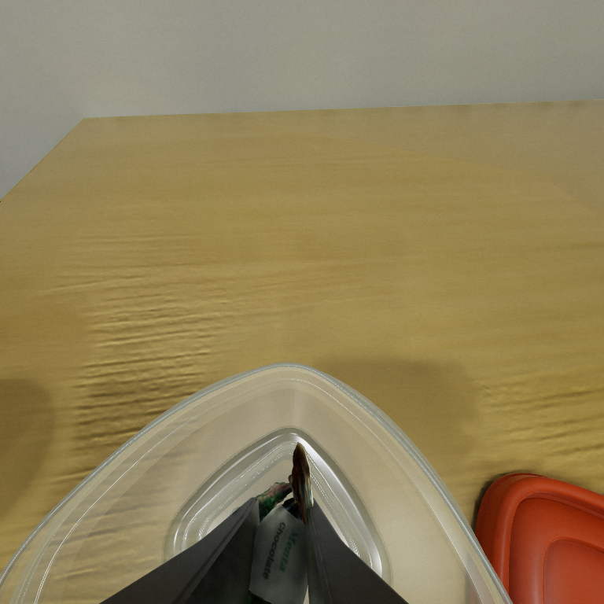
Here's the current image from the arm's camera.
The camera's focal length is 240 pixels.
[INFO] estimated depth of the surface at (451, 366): 0.167 m
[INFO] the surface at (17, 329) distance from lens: 0.182 m
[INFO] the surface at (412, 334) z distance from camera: 0.180 m
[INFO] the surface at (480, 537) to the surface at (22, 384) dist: 0.277 m
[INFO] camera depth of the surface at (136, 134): 0.367 m
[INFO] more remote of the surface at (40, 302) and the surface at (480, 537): the surface at (40, 302)
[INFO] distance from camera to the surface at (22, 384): 0.160 m
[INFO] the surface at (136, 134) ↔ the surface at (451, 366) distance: 0.501 m
